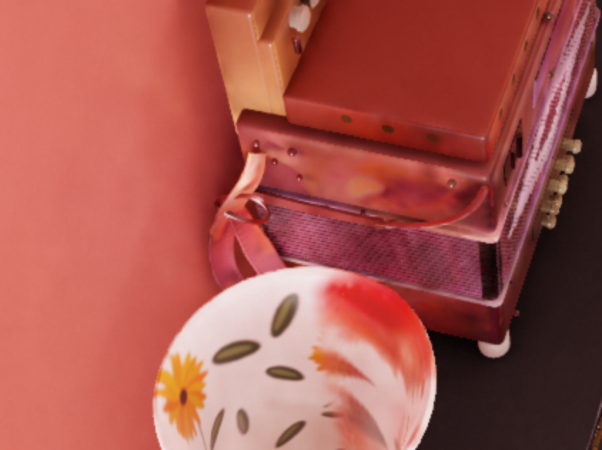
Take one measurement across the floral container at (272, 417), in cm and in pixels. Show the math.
True size: about 12.0 cm
Endpoints: (154, 417), (429, 417)
Size in pixels = 429 - 154 = 275 px
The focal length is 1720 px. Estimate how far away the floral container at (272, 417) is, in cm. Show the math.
Distance from the camera = focal length * true size / size in pixels = 1720 * 12.0 / 275 = 75.1 cm
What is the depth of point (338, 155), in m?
1.004
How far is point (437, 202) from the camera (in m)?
1.011
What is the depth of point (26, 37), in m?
0.802
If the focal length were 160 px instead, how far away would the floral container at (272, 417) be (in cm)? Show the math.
Distance from the camera = focal length * true size / size in pixels = 160 * 12.0 / 275 = 7.0 cm
